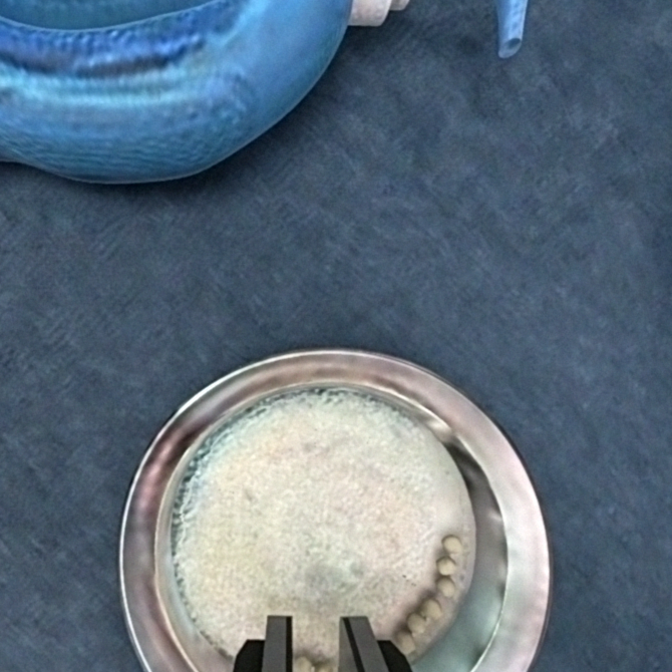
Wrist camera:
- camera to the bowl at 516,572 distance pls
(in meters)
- 0.104 m
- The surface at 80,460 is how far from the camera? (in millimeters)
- 122 mm
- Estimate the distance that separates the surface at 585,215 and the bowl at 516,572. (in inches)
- 6.3 in
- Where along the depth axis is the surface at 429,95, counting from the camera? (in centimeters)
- 18.8 cm
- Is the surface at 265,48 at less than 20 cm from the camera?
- yes
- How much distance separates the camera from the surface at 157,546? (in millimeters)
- 91 mm
